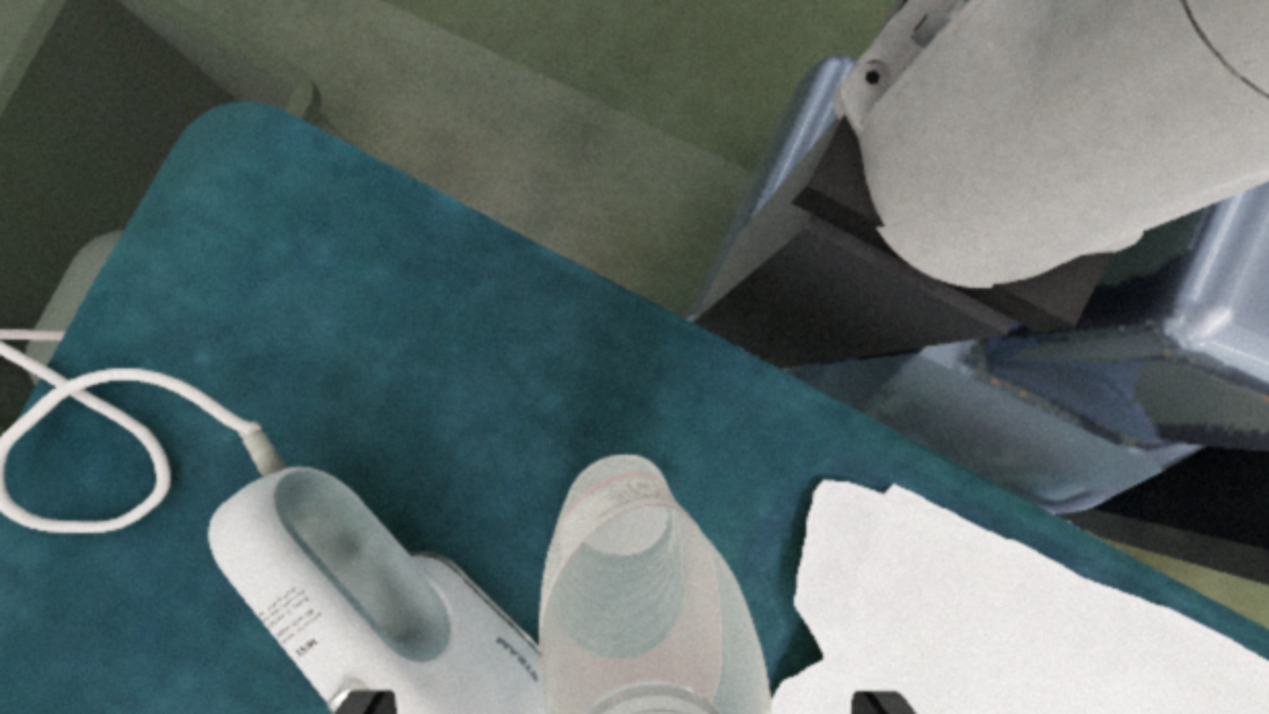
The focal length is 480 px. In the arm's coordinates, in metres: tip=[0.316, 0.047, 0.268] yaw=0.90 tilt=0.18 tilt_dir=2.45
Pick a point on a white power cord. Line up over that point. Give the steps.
White power cord: pixel (1, 451)
Where the gripper would land: (610, 499)
Offset right in the image ~ -0.326 m
Offset up in the image ~ 0.034 m
Image right, in the arm's axes = (cos(yaw), sin(yaw)) = (cos(0.90), sin(0.90)) = (0.622, 0.783)
Image up, in the arm's axes = (-sin(yaw), cos(yaw)) = (-0.783, 0.622)
Move = offset right * image right + offset up * image up = -0.326 * (0.622, 0.783) + 0.034 * (-0.783, 0.622) = (-0.229, -0.234) m
New position = tip + move = (0.316, 0.047) + (-0.229, -0.234) = (0.087, -0.187) m
Distance to move = sqrt((-0.229)**2 + (-0.234)**2) = 0.327 m
Lined up to begin with (within 0.02 m)? 0.327 >= 0.02, so no
